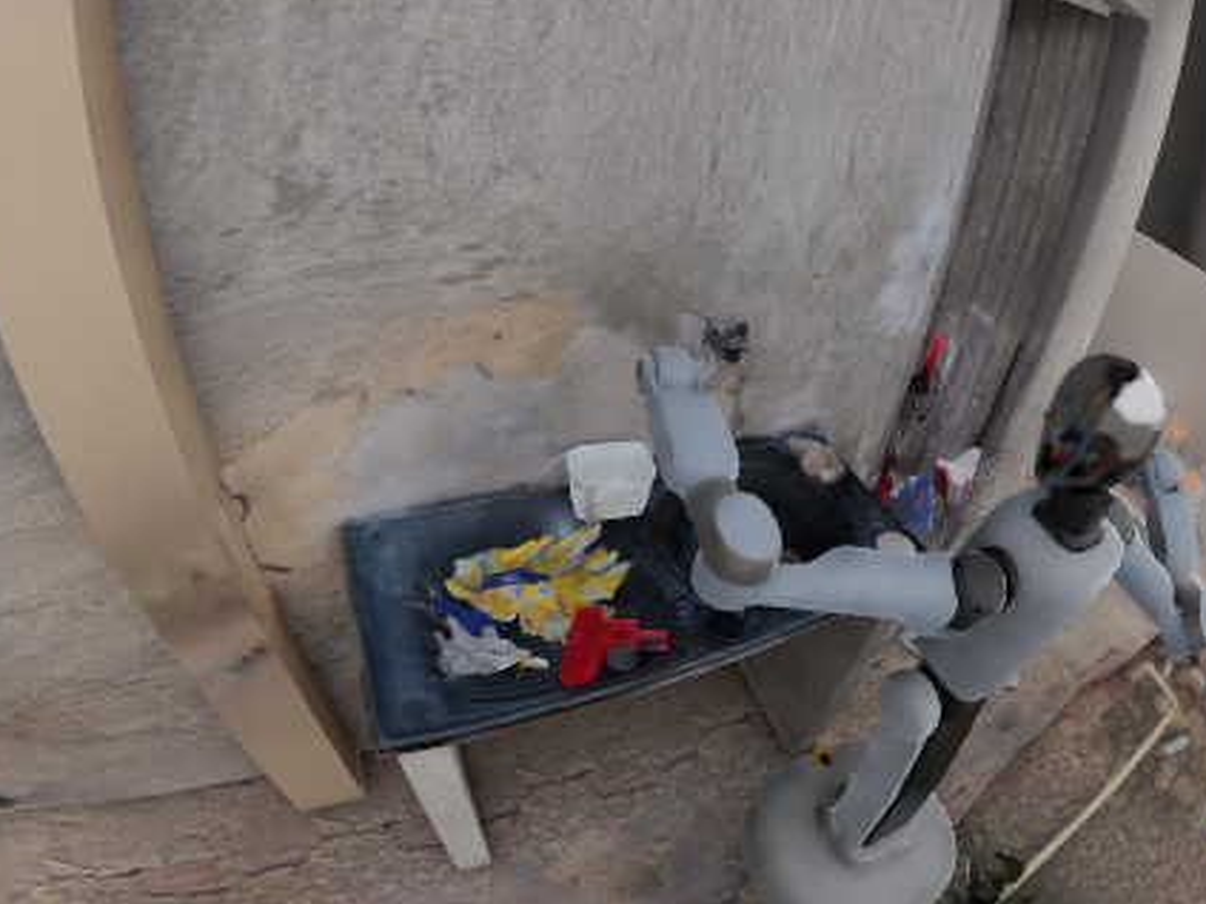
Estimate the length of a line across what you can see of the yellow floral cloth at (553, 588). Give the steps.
True size ~ 32.6 cm
Opposite edges: (476, 610), (632, 567)
Size in pixels = sqrt((632 - 476)**2 + (610 - 567)**2) = 162 px
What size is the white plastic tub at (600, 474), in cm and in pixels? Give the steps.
True size ~ 16.4 cm
Opposite edges: (607, 442), (617, 518)
Size in pixels = sqrt((617 - 607)**2 + (518 - 442)**2) = 77 px
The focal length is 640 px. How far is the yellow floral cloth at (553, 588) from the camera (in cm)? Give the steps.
Distance from the camera = focal length * true size / size in pixels = 640 * 32.6 / 162 = 128.8 cm
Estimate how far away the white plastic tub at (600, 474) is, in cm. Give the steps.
Distance from the camera = focal length * true size / size in pixels = 640 * 16.4 / 77 = 136.3 cm
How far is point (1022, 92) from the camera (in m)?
1.429
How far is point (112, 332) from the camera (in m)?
0.662
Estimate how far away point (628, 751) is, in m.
1.861
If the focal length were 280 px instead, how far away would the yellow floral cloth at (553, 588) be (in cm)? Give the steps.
Distance from the camera = focal length * true size / size in pixels = 280 * 32.6 / 162 = 56.3 cm
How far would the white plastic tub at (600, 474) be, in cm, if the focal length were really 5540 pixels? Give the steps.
Distance from the camera = focal length * true size / size in pixels = 5540 * 16.4 / 77 = 1179.9 cm
